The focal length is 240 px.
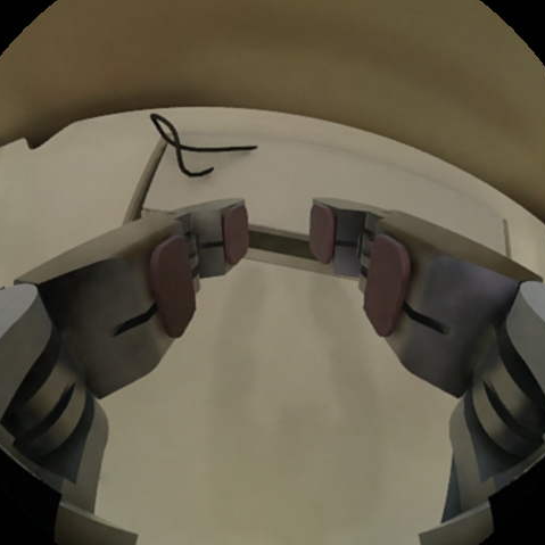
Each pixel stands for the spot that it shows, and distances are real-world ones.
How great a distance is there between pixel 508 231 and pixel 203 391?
44.7cm

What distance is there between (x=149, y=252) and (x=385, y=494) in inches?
12.74

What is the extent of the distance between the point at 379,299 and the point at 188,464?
0.794 ft

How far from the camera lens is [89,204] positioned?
0.223 metres

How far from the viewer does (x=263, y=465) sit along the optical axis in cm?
17.5

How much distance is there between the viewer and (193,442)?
0.179m

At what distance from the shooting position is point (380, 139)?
244 mm

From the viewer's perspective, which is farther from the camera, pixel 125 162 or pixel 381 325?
pixel 125 162

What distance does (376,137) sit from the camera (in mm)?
244

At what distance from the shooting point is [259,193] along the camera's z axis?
0.216 m

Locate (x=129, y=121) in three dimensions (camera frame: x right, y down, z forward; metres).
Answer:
(-0.205, -0.218, 0.249)

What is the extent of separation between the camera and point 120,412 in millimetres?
181

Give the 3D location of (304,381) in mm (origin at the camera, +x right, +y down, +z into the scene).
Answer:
(28, 96, 193)

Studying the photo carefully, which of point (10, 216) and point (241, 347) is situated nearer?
point (241, 347)

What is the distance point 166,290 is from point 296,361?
0.161m

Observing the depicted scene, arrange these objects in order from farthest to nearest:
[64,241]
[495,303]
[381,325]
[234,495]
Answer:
[64,241], [234,495], [381,325], [495,303]

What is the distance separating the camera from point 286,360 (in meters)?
0.196
